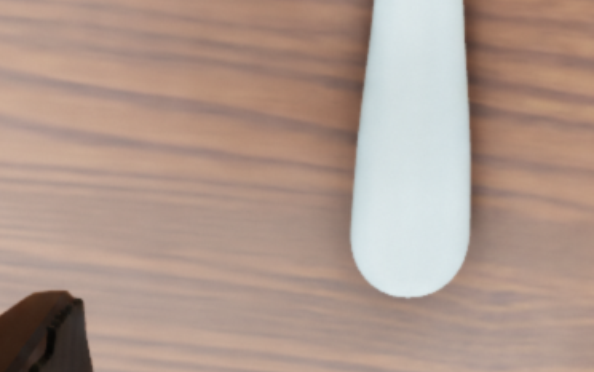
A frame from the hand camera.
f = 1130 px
Can you tell if the pale blue knife at (x=414, y=254) is more than 10 centimeters away from the camera?
Answer:
Yes
Where along the depth axis is the surface at (x=131, y=26), counting from the camera? (in cm) Answer in a sentence.
Answer:
The distance between the lens and the surface at (x=131, y=26) is 20.0 centimeters.
What's the depth to the surface at (x=206, y=39)? (in cm) Answer in a sentence.
Answer:
In camera coordinates, the surface at (x=206, y=39) has a depth of 20.1 centimeters.
Estimate the distance between the camera and the surface at (x=192, y=347). (in cm) Answer in a sentence.
Answer:
The camera sees the surface at (x=192, y=347) at a depth of 23.3 centimeters.
